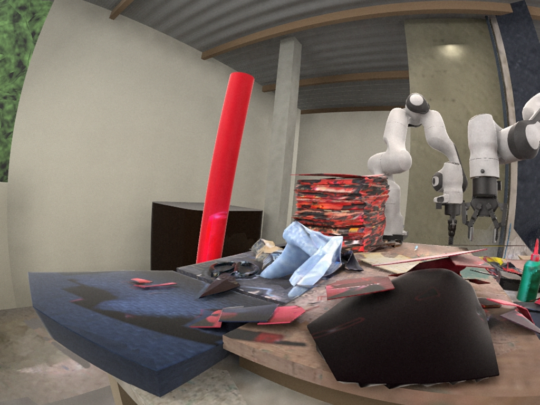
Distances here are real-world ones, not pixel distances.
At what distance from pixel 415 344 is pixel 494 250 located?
163.6 cm

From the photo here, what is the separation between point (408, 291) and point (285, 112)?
202.6cm

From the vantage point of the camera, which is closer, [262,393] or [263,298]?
[262,393]

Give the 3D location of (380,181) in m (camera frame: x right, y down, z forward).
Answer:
(0.377, -0.071, 0.859)

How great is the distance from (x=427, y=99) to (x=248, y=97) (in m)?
1.368

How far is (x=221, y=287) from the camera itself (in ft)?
1.534

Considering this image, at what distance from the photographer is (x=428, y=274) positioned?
30.0cm

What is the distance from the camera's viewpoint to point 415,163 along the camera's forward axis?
154.4 centimetres

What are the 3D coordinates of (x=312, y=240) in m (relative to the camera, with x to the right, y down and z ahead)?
(0.082, 0.073, 0.511)

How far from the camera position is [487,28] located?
3.797 feet

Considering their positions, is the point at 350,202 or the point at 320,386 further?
the point at 350,202

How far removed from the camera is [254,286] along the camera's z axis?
0.511 meters

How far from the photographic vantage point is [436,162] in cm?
146.5

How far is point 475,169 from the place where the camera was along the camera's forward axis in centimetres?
54.5

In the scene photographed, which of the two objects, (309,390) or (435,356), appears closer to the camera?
(435,356)

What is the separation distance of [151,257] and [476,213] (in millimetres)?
1968

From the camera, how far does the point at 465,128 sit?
134.3 centimetres
